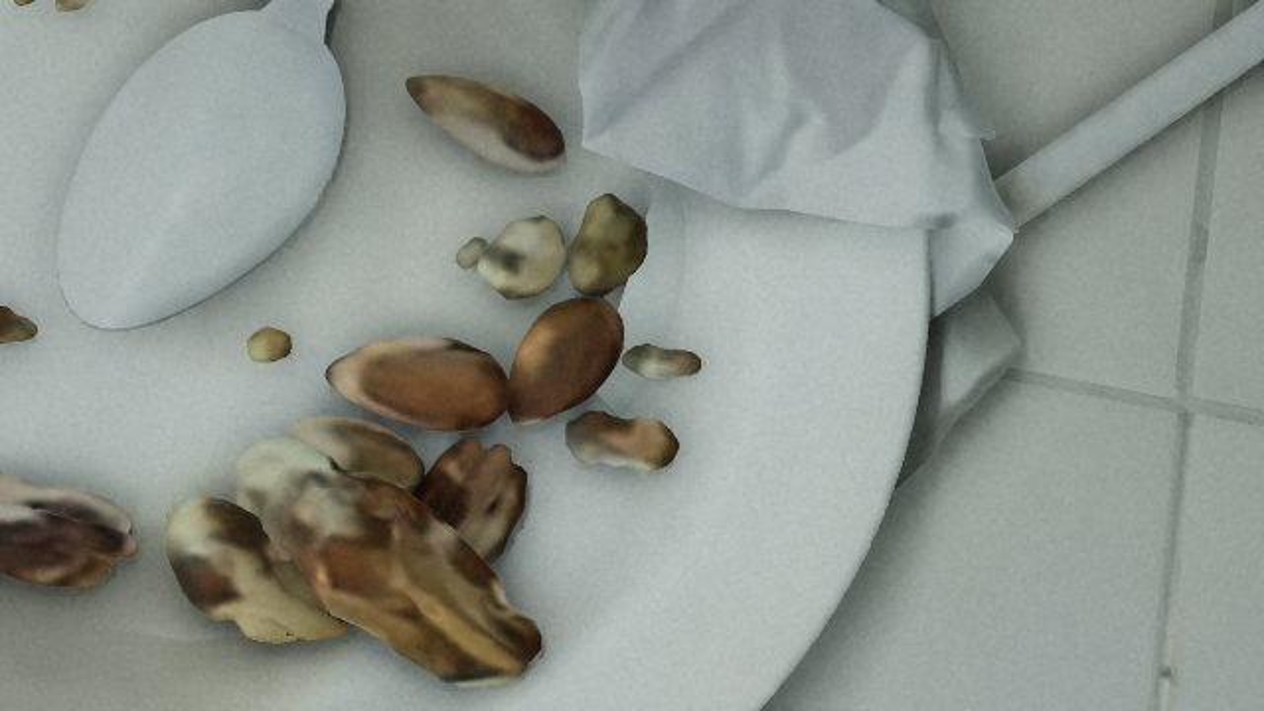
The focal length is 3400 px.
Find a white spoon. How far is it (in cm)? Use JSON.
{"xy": [168, 237], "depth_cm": 49.3}
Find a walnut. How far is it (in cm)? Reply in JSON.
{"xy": [409, 553], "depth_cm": 47.3}
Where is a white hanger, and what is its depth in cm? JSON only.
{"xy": [1148, 109], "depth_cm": 53.2}
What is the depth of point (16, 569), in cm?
47.4
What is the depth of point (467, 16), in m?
0.520
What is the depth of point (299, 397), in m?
0.494
